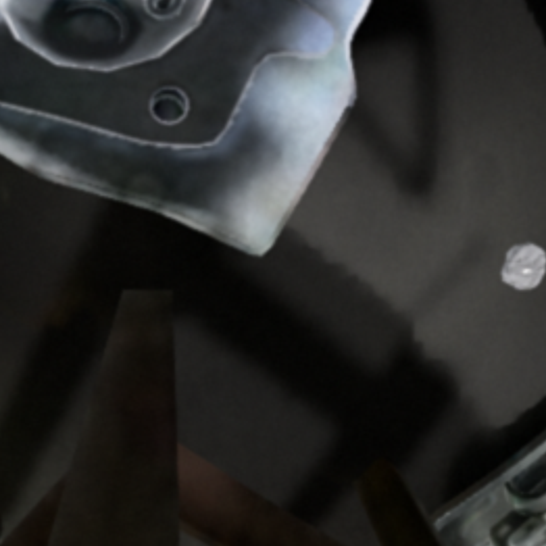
please estimate depth for the spot at pixel [103, 88]
Give it in centimeters. Leave out the unit.
Answer:
11.2
What's the camera depth reading for the spot at pixel [321, 78], in centimeters? Leave out the unit.
Answer:
12.6
Depth to the spot at pixel [42, 123], please. Give it in centimeters. Leave out the unit.
Answer:
11.2
I'd like the distance from the camera to the spot at pixel [165, 440]. Give it in centimeters. Leave out the unit.
Answer:
11.6
Depth estimate for the spot at pixel [249, 130], please. Give it in centimeters. Leave out the unit.
Answer:
12.4
Estimate depth: the spot at pixel [165, 182]. Give it in centimeters. Leave out the unit.
Answer:
12.2
